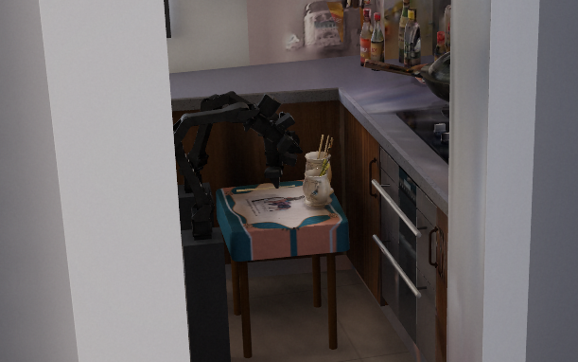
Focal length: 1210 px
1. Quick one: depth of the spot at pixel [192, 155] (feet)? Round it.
around 15 ft
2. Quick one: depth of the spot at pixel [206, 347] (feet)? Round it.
around 14 ft
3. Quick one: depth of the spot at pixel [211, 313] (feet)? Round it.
around 14 ft
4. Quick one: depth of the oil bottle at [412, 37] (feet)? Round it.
around 16 ft
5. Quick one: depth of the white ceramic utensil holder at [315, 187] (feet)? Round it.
around 14 ft
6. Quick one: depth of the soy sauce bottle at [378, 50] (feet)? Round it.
around 16 ft
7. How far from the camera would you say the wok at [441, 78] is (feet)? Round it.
around 14 ft
